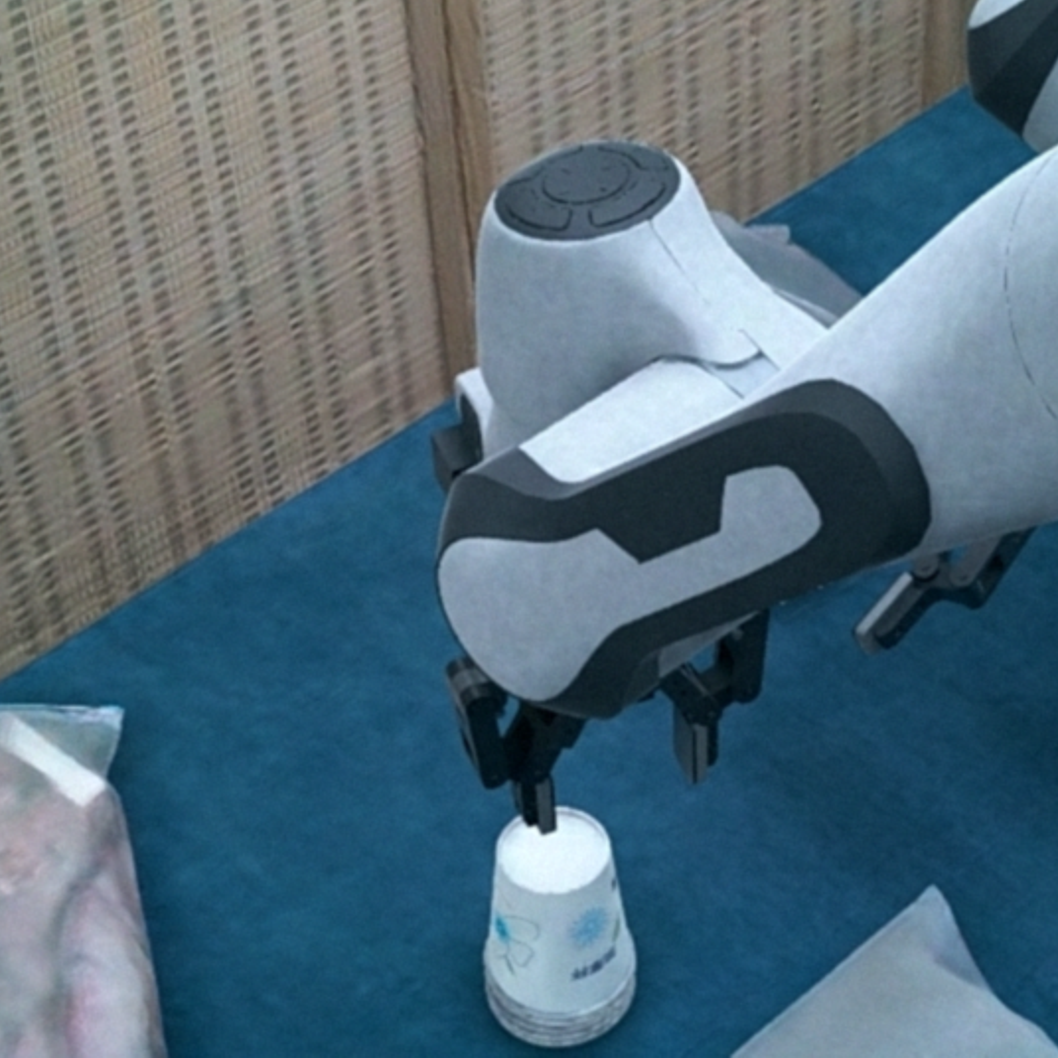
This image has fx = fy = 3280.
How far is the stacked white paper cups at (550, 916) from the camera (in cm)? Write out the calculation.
True span ~ 6.4 cm
Edge pixels: (489, 930), (621, 900)
Span in pixels = sqrt((621 - 489)**2 + (930 - 900)**2) = 135 px
Distance = focal length * true span / span in pixels = 3280 * 6.4 / 135 = 155.5 cm
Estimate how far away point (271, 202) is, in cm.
219.6
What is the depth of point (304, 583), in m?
1.79
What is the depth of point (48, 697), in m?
1.73
